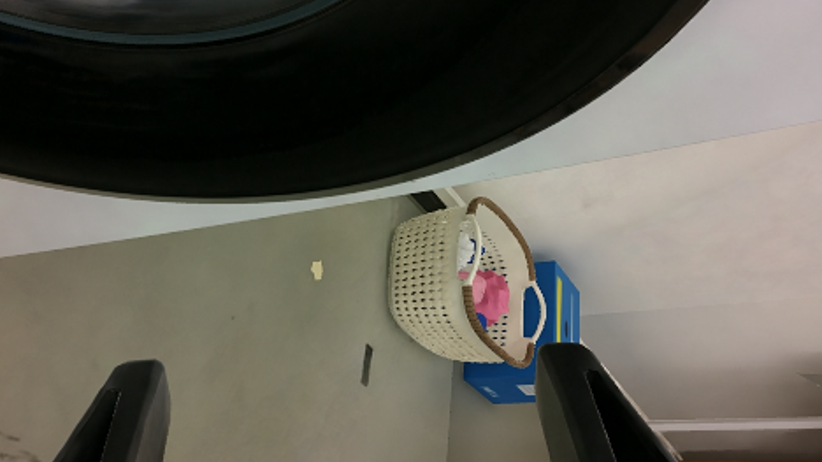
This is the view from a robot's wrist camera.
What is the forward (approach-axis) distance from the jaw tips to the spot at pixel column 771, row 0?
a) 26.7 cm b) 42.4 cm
a

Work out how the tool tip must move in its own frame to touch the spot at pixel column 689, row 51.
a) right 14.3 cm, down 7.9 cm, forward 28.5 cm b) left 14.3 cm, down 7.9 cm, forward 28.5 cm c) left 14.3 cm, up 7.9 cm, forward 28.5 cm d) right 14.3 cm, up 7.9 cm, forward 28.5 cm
a

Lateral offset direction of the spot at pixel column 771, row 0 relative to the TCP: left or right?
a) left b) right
b

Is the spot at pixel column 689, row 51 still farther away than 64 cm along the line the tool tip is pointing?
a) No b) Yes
a

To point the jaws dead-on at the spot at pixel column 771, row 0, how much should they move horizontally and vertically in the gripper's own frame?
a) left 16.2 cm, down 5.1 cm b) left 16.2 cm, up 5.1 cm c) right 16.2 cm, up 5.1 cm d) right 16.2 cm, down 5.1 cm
d

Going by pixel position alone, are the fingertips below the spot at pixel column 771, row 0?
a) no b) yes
b

